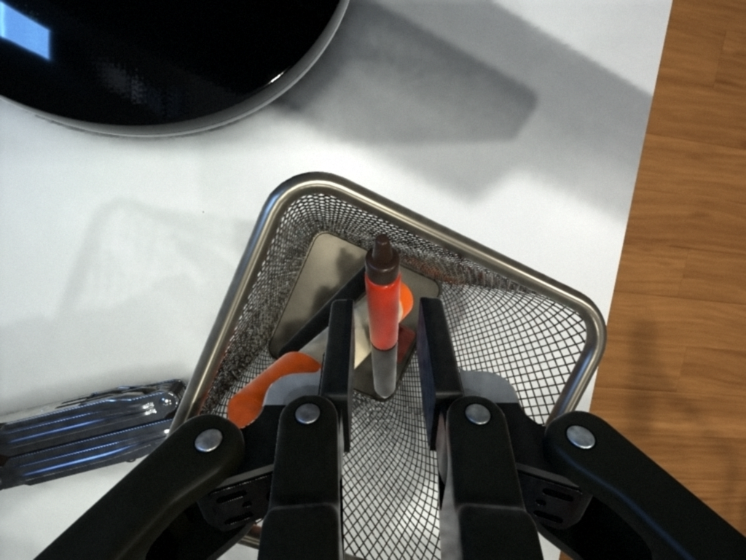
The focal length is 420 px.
Which is closer to the hand's fingertips, the mesh pen holder @ x=334, y=265 or the spot at x=559, y=275? Format: JSON
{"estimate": "mesh pen holder @ x=334, y=265"}

Left or right: which way must the jaws travel to line up with the spot at x=3, y=164? Format: JSON
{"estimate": "left"}

tool tip to the spot at x=258, y=129, distance please
In centimeters, please. Format: JSON
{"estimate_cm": 12.0}

what's the forward distance to the spot at x=3, y=164 from the fingertips along the approach axis
In centimeters, please. Format: JSON
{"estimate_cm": 8.1}

